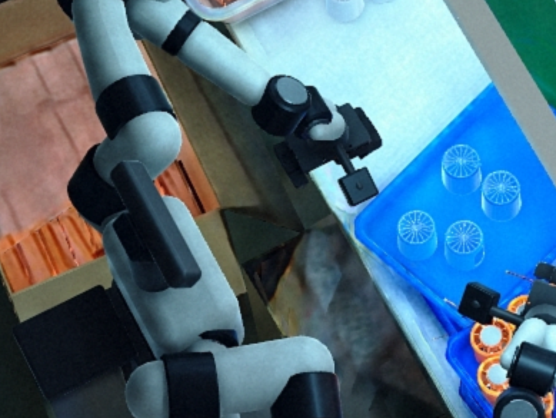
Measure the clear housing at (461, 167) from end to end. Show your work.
True size ≈ 7.3 cm
Edges: (461, 144), (461, 195)
Apparent size = 195 - 144 = 51 px
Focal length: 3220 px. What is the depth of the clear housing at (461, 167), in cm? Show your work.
Distance = focal length · true size / apparent size = 3220 · 7.3 / 51 = 460.9 cm
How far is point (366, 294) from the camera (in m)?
4.997
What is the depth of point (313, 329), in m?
4.983
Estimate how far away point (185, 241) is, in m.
3.877
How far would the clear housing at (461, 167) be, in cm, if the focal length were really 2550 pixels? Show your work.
Distance = focal length · true size / apparent size = 2550 · 7.3 / 51 = 365.0 cm
